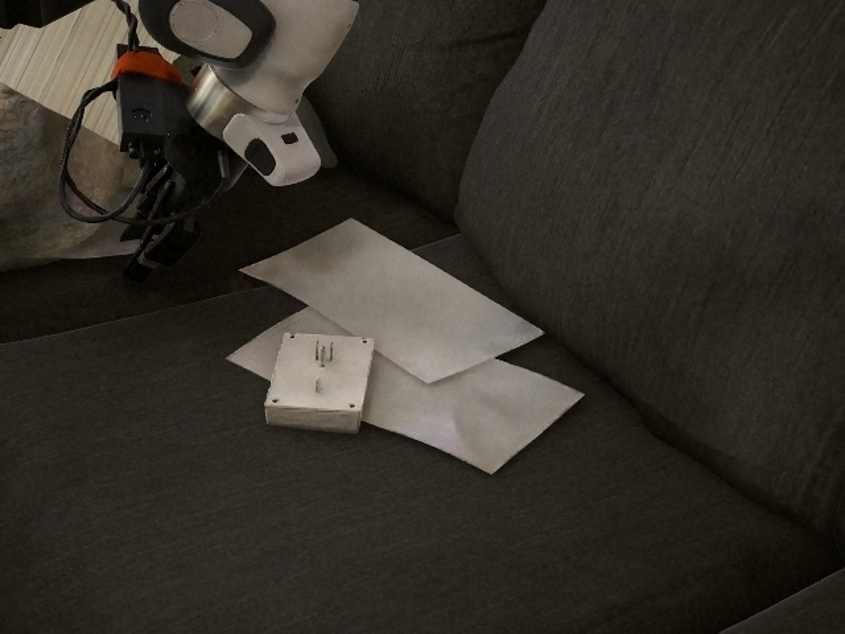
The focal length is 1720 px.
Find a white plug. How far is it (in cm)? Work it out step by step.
Pixel: (329, 398)
Endpoints: (272, 375), (366, 387)
Apparent size = √((366 − 272)² + (387 − 375)²) = 95 px
Actual size ≈ 8.2 cm
Distance from the camera = focal length × actual size ÷ apparent size = 1720 × 8.2 ÷ 95 = 148.5 cm
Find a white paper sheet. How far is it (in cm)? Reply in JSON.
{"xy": [519, 399], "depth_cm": 148.8}
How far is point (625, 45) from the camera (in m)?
1.460
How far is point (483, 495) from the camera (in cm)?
136.9
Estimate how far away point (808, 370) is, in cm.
133.6
